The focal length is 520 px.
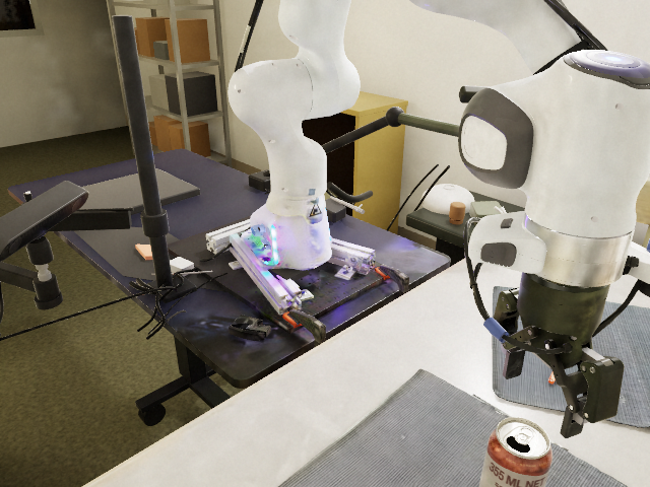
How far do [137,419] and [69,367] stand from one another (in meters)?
0.421

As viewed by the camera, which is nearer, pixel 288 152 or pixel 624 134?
pixel 624 134

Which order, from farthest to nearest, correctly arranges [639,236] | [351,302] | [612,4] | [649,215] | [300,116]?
[639,236], [612,4], [649,215], [351,302], [300,116]

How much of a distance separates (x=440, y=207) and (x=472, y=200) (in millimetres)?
152

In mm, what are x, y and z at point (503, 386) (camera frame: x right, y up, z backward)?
(271, -217, -793)

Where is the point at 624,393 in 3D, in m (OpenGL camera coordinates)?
(0.448, -0.224, -0.781)

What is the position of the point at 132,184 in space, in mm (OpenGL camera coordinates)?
(-575, 178, -1560)

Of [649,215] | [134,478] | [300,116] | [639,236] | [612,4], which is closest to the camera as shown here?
[134,478]

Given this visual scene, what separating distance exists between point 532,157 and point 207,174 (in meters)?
1.399

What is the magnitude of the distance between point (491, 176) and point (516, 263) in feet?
0.267

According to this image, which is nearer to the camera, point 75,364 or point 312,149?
point 312,149

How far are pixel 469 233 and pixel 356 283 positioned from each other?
3.357 feet

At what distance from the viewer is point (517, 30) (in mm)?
567

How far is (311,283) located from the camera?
107.6cm

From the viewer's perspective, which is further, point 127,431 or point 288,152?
point 127,431

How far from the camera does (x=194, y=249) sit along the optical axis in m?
1.210

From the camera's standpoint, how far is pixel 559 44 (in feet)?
1.741

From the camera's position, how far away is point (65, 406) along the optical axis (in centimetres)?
177.7

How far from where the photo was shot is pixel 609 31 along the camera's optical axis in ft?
5.902

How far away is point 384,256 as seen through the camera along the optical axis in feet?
3.975

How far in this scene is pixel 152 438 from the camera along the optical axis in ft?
5.427

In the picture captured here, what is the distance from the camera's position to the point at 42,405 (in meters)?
1.780

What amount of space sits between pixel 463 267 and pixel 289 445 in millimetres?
594
